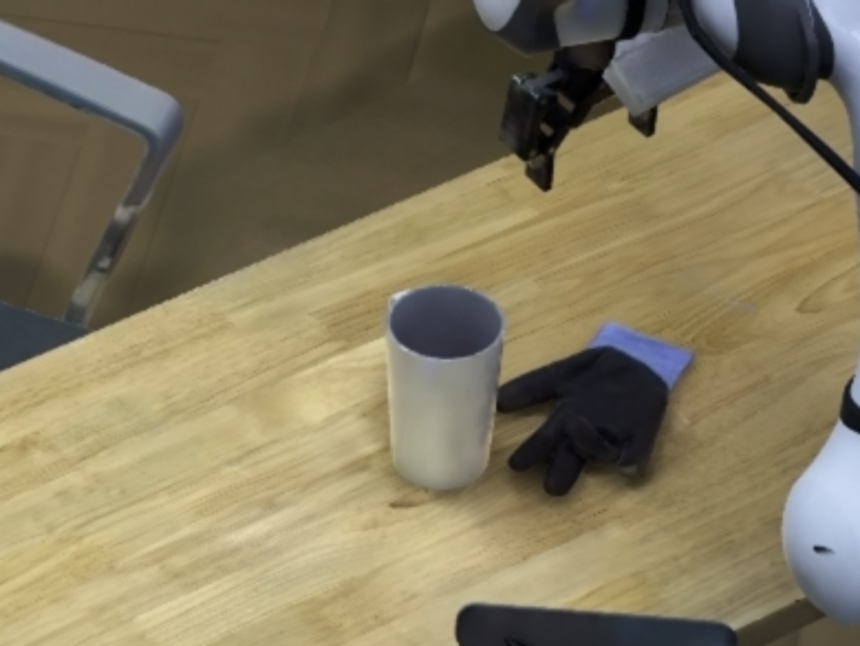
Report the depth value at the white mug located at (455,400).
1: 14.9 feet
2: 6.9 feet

1: 14.9 feet

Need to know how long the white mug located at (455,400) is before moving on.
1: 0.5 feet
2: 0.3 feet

1: 0.5 feet

